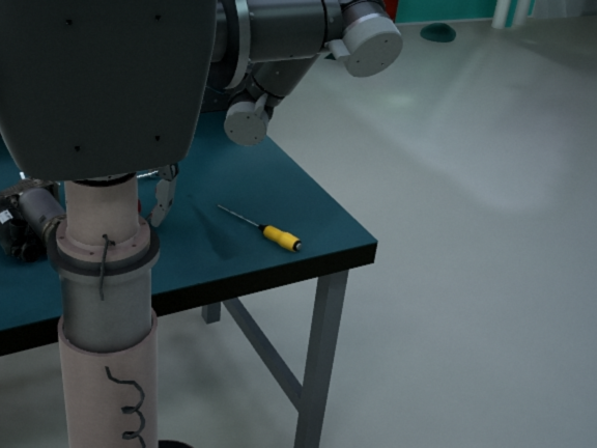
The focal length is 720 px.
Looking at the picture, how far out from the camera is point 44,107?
2.735 ft

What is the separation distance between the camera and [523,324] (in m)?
2.654

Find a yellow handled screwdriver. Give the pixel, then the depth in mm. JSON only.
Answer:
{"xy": [291, 242], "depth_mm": 1494}

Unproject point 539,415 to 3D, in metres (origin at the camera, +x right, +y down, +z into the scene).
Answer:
(0.761, 0.604, 2.266)

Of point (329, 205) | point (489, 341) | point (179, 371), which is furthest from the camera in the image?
point (489, 341)

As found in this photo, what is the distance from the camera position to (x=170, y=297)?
1366mm

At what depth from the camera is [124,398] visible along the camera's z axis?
3.787ft

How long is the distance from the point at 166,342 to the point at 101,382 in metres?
1.266

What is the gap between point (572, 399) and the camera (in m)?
2.341

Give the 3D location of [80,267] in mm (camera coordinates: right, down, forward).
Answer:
(-312, 61, 1022)

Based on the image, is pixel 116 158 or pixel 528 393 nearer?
pixel 116 158

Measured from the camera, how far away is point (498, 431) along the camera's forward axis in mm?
2188

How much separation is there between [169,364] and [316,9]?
1552 mm

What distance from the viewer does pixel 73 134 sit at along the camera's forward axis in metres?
0.865

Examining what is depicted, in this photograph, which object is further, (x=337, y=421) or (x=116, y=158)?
(x=337, y=421)

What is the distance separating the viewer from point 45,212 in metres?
1.404

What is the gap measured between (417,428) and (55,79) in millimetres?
1683

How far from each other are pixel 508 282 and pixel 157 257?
6.864ft
